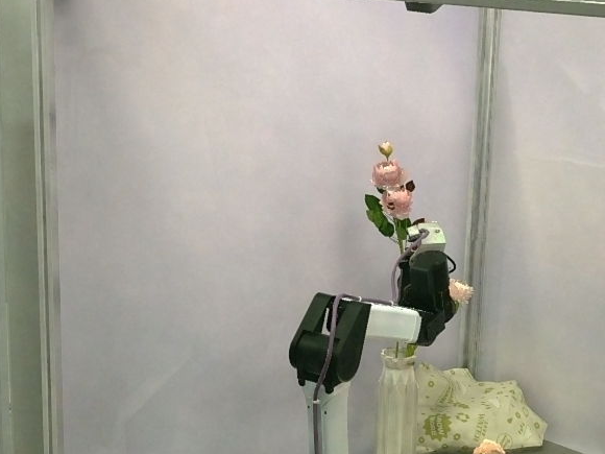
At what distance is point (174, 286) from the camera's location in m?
2.024

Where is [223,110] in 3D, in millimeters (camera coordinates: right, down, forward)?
(-131, -195, 2028)

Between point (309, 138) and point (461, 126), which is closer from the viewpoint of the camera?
point (309, 138)

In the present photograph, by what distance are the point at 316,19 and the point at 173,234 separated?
469mm

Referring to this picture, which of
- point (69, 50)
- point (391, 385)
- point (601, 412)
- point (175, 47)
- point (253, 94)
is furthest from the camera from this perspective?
point (601, 412)

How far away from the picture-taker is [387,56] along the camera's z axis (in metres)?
2.299

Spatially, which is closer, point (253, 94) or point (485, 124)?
point (253, 94)

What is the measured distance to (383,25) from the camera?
2274 millimetres

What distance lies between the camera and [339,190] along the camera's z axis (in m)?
2.272

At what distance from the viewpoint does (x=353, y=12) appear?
2208 millimetres

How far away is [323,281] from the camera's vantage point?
2.289 metres

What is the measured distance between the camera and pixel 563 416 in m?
2.521

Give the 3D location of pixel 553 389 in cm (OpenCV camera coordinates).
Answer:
(52.6, 34.1, 252.9)

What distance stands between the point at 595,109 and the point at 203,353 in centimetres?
90.2

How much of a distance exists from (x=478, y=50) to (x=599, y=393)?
0.745m

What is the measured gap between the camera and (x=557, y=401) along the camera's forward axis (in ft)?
8.288

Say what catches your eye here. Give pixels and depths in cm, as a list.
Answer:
- white vase (400, 402): 230.5 cm
- pink flowers (390, 186): 214.3 cm

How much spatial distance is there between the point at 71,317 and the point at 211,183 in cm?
33.1
